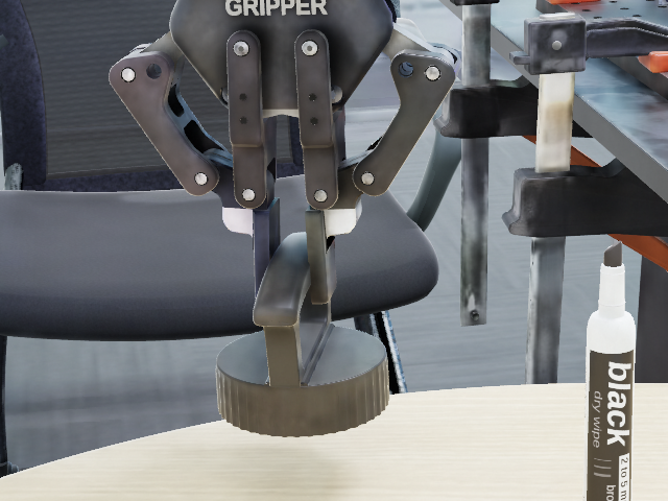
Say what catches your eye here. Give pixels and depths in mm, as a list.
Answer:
- whiteboard marker (612, 355): 594 mm
- black bottle cap (263, 376): 667 mm

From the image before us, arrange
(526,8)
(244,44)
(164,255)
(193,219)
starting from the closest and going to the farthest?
(244,44) → (526,8) → (164,255) → (193,219)

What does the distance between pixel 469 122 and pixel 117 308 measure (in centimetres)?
63.1

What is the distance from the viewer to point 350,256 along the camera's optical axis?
1776mm

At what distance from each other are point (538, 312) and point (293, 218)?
944mm

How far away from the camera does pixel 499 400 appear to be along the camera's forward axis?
76.6 centimetres

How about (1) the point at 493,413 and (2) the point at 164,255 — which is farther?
(2) the point at 164,255

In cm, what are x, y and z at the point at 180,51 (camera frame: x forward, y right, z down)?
(65.1, -5.8, -7.5)

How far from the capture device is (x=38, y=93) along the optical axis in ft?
6.696

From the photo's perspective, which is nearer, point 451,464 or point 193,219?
point 451,464

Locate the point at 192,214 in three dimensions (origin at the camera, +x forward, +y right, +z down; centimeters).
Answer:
(195.3, -16.0, -4.1)

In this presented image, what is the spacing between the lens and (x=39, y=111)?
6.739 feet

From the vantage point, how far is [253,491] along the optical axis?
2.252 ft

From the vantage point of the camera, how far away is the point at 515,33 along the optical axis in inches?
43.37

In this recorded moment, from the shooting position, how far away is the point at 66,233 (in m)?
1.871

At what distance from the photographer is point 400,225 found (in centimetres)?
184.1

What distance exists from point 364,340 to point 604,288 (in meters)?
0.135

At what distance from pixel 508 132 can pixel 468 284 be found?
0.370 ft
